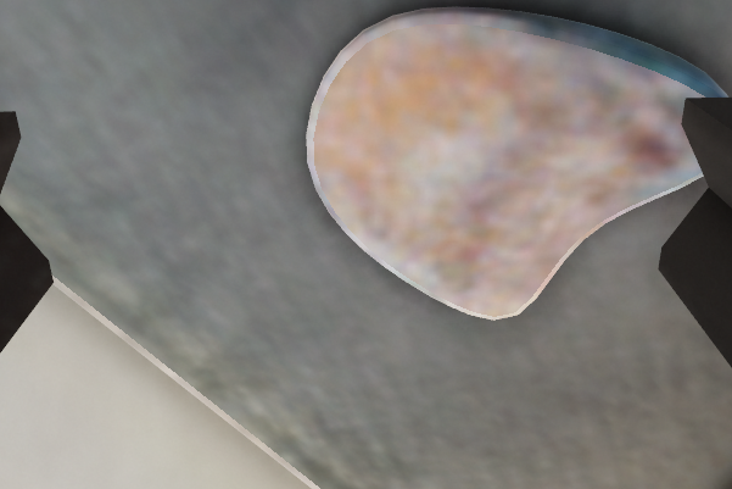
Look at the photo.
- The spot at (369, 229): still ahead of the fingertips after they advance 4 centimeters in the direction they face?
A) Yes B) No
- B) No
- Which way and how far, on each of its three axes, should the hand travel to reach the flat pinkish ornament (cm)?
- Right: 1.9 centimeters, then up: 0.3 centimeters, then forward: 2.0 centimeters.
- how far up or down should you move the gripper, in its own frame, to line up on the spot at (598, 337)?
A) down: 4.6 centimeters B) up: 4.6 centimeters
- A) down: 4.6 centimeters
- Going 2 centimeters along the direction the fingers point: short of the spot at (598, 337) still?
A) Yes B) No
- A) Yes
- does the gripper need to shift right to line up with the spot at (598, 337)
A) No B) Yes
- B) Yes
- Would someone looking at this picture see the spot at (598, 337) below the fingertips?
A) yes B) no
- A) yes
